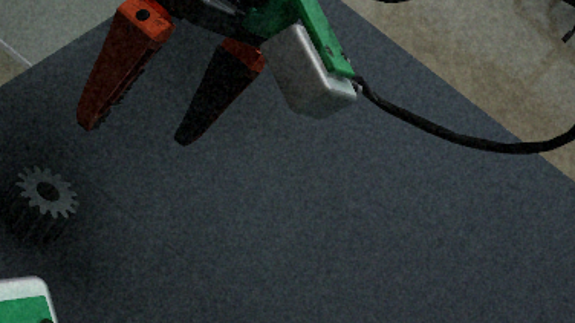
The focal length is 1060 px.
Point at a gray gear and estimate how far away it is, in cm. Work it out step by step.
Location: (35, 212)
Opposite edges: (20, 232), (59, 174)
Apparent span = sqrt((59 - 20)^2 + (232 - 174)^2) = 70 px
True span: about 4.3 cm
Distance = focal length * true span / apparent span = 1060 * 4.3 / 70 = 65.1 cm
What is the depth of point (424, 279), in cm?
83.7
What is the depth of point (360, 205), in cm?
87.1
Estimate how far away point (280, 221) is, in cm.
79.3
